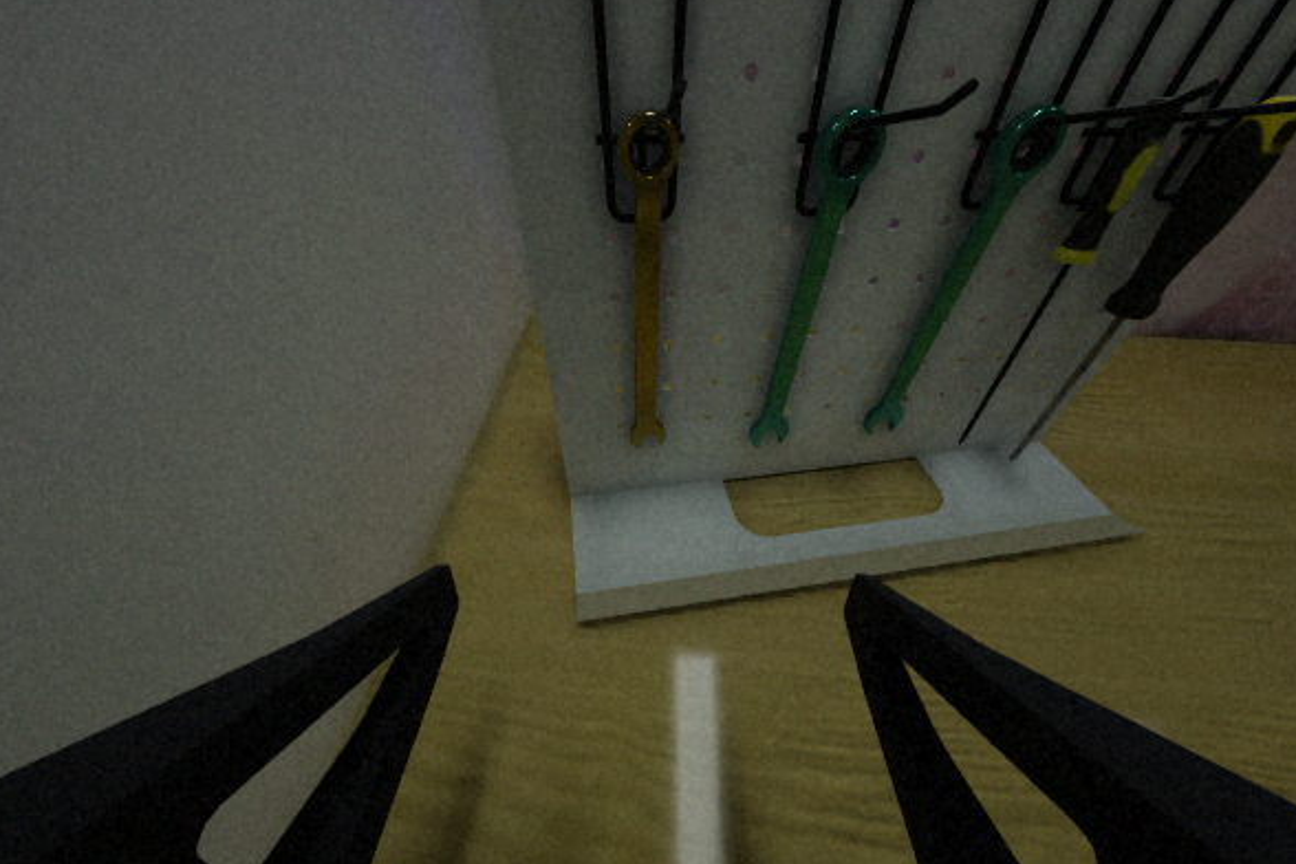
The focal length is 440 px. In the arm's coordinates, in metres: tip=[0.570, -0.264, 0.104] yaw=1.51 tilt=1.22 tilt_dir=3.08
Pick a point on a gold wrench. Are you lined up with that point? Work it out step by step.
Gold wrench: at (649, 228)
Where the gripper would land if lowered straight down: (644, 707)
Gap right in the picture ≈ -0.005 m
Gap up in the picture ≈ 0.136 m
Picture right, in the arm's axes = (cos(yaw), sin(yaw)) = (cos(1.51), sin(1.51)) = (0.061, 0.998)
Picture up, in the arm's axes = (-sin(yaw), cos(yaw)) = (-0.998, 0.061)
Move = gap right * picture right + gap up * picture up = -0.005 * (0.061, 0.998) + 0.136 * (-0.998, 0.061) = (-0.136, 0.003) m
Goal = tip + move = (0.570, -0.264) + (-0.136, 0.003) = (0.434, -0.261) m
Length of the move = sqrt((-0.136)^2 + 0.003^2) = 0.136 m
Lined up (within 0.02 m)? 0.136 >= 0.02, so no
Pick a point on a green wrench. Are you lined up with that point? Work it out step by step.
Green wrench: at (770, 422)
Where the gripper would land if lowered straight down: (644, 707)
Gap right in the picture ≈ 0.070 m
Gap up in the picture ≈ 0.145 m
Picture right, in the arm's axes = (cos(yaw), sin(yaw)) = (cos(1.51), sin(1.51)) = (0.061, 0.998)
Picture up, in the arm's axes = (-sin(yaw), cos(yaw)) = (-0.998, 0.061)
Move = gap right * picture right + gap up * picture up = 0.070 * (0.061, 0.998) + 0.145 * (-0.998, 0.061) = (-0.140, 0.079) m
Goal = tip + move = (0.570, -0.264) + (-0.140, 0.079) = (0.430, -0.185) m
Length of the move = sqrt((-0.140)^2 + 0.079^2) = 0.161 m
Lined up (within 0.02 m)? 0.161 >= 0.02, so no
